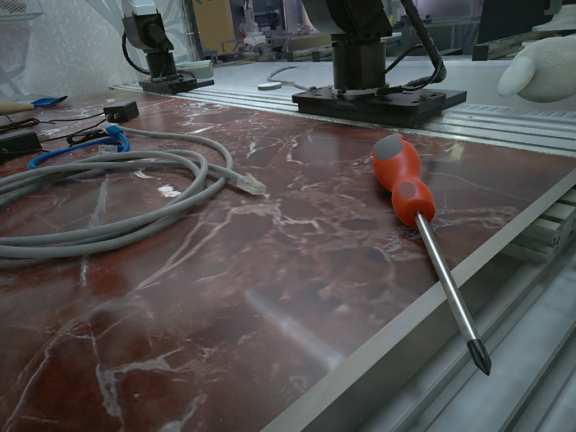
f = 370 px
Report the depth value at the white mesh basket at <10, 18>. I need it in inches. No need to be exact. 36
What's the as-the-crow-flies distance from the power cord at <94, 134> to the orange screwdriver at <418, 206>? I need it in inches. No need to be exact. 18
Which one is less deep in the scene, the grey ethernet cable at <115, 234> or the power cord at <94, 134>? grey ethernet cable
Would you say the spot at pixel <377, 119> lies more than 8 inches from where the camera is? yes
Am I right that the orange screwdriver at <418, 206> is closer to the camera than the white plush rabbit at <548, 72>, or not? yes
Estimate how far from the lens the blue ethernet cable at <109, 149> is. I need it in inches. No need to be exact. 15
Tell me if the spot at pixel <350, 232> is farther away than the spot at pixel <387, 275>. yes
